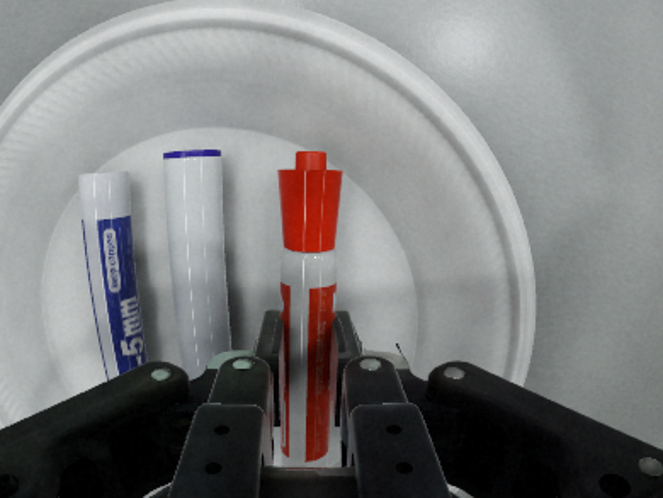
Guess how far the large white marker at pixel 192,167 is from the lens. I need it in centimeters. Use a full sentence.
From the lens, the large white marker at pixel 192,167 is about 11.4 centimeters away.

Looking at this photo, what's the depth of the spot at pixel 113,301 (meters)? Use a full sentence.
The distance from the camera to the spot at pixel 113,301 is 0.122 meters.

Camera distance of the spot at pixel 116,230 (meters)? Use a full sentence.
The camera is separated from the spot at pixel 116,230 by 0.119 meters.

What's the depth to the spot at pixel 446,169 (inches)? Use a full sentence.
Seen from the camera, the spot at pixel 446,169 lies at a depth of 4.5 inches.

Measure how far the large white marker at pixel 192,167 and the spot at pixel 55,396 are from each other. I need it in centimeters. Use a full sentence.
The straight-line distance between the large white marker at pixel 192,167 and the spot at pixel 55,396 is 12.2 centimeters.

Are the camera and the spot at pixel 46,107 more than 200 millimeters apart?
no

